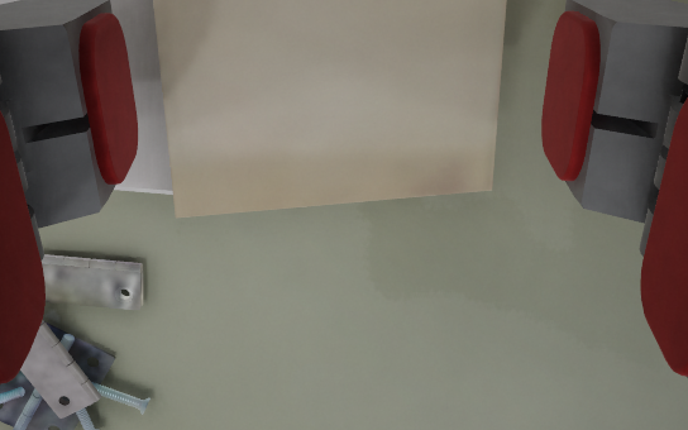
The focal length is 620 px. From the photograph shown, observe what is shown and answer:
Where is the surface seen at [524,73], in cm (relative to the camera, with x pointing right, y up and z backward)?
(6.1, 4.8, -21.0)

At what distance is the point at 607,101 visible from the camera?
10.8 cm

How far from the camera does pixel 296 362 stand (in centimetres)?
24.6

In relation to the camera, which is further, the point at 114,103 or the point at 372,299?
the point at 372,299

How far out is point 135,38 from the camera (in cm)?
16.3

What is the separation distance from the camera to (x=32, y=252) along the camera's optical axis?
0.080 m

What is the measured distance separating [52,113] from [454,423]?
0.678 ft

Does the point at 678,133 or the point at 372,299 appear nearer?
the point at 678,133

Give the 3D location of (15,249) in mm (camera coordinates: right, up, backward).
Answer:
(-39, -4, -74)

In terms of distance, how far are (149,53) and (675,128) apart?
0.132 meters

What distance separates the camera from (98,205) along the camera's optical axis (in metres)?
0.116

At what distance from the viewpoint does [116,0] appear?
6.29 inches

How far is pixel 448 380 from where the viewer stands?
0.820 ft

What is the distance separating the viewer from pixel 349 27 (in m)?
0.147

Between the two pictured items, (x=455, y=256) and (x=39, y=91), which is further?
(x=455, y=256)

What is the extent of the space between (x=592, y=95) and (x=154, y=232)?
0.165 metres

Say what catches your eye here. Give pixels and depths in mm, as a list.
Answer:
- silver metal hinge (49, 362): 231 mm
- screw (115, 395): 242 mm
- folded hinge (114, 276): 227 mm

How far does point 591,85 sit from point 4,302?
97 millimetres
